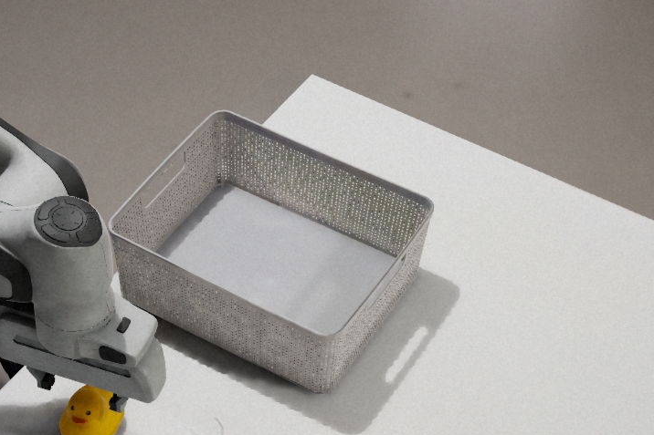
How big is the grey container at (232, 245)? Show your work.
True size ≈ 36.3 cm
Opposite edges: (142, 183), (394, 306)
Apparent size = √((394 - 142)² + (306 - 183)²) = 280 px
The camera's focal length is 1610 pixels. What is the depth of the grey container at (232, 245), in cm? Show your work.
Depth = focal length · true size / apparent size = 1610 · 36.3 / 280 = 208.7 cm
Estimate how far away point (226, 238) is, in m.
2.174
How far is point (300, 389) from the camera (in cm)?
199.9
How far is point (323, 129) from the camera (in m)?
2.353
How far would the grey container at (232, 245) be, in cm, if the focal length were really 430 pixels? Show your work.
Depth = focal length · true size / apparent size = 430 · 36.3 / 280 = 55.7 cm
